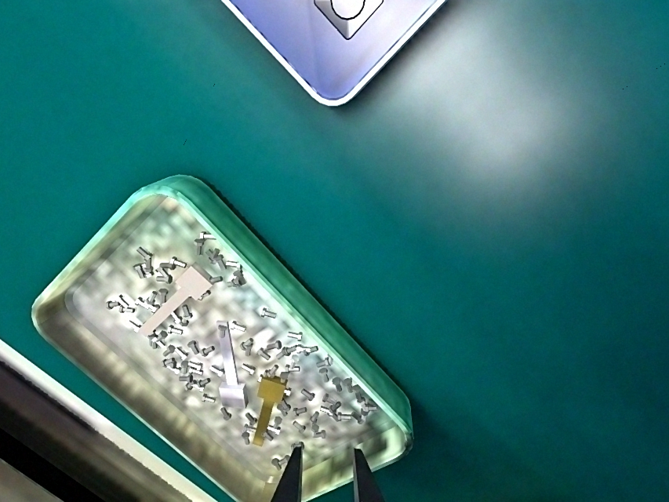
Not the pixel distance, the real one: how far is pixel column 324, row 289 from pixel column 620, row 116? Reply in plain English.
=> Roughly 7.2 centimetres.
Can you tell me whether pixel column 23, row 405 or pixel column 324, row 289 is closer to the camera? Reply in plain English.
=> Should be pixel column 324, row 289.
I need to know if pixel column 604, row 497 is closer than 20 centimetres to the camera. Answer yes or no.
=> yes
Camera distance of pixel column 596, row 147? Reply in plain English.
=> I'd say 8.4 centimetres.
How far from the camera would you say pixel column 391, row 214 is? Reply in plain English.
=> Roughly 9.5 centimetres from the viewpoint.
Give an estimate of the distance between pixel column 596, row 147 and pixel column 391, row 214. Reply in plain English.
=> ~4.2 centimetres
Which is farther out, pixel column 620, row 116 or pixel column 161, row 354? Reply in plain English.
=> Pixel column 161, row 354 is the farther one.
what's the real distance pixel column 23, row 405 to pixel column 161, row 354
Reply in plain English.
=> roughly 6.8 centimetres
